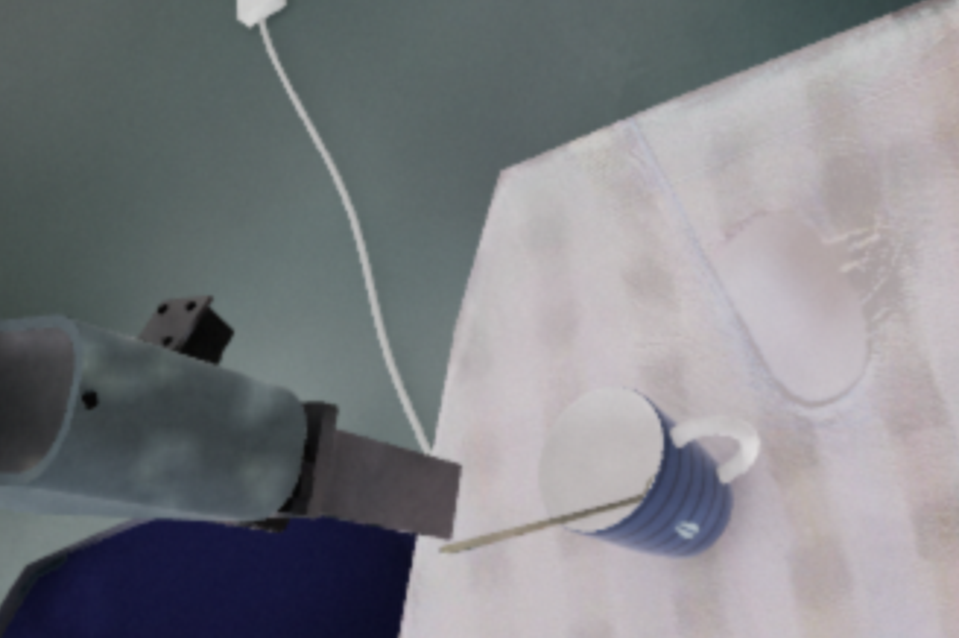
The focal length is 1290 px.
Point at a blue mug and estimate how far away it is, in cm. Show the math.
Pixel: (609, 422)
Endpoints: (544, 445), (733, 498)
Size in the image = √((733 − 544)² + (498 − 445)²) = 196 px
Physical size ≈ 10.7 cm
Distance from the camera = focal length × physical size / size in the image = 1290 × 10.7 / 196 = 70.4 cm
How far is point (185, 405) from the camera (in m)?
0.375
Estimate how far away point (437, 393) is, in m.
2.000
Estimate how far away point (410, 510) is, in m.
0.485
